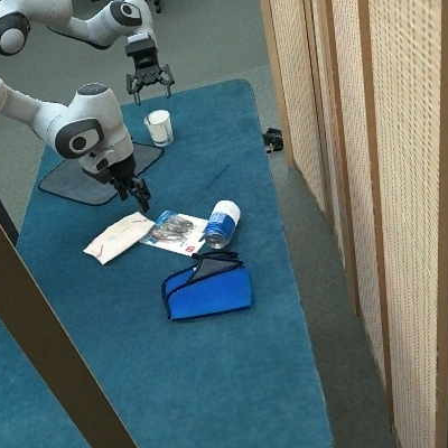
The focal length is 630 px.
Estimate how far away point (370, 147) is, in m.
1.184
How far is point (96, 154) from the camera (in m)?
1.449
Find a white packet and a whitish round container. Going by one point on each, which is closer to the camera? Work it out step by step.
White packet: pixel (105, 248), depth ≈ 156.3 cm
Whitish round container: pixel (164, 127), depth ≈ 186.1 cm
Compare the depths: 156.3 < 186.1
Closer to the camera: white packet
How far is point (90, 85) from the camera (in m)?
1.397
